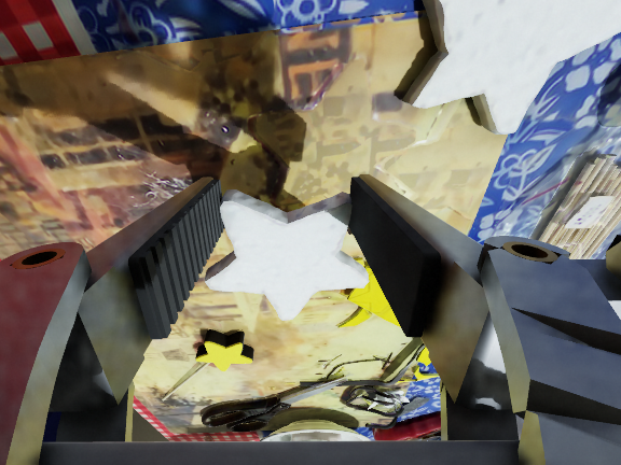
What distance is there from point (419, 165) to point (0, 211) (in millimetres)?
250

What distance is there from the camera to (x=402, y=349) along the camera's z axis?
273 millimetres

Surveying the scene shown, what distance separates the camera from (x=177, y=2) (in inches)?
4.04

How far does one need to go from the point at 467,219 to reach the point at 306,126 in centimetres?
11.8

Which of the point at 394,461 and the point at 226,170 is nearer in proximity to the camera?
the point at 394,461

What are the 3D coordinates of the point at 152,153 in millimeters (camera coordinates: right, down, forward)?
(-85, -42, 136)

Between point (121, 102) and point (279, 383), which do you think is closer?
point (121, 102)

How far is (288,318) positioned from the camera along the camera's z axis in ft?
0.48

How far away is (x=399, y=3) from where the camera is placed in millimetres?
113

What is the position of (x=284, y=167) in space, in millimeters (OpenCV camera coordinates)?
(-16, -36, 148)

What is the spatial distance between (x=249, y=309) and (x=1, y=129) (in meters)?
0.18

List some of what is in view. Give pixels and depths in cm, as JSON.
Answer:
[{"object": "long black strip", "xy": [382, 383], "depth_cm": 30.5}, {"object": "black scissors", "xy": [247, 410], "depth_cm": 31.7}, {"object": "yellow foam star", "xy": [237, 351], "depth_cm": 23.2}, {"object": "white star", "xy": [285, 258], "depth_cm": 12.0}]

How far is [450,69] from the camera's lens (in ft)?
0.39

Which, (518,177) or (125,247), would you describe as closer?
(125,247)

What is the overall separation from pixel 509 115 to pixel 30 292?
0.17 m

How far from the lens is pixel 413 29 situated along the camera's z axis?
0.386 ft

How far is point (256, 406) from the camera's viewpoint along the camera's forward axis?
0.32 meters

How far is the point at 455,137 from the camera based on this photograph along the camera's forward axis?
148mm
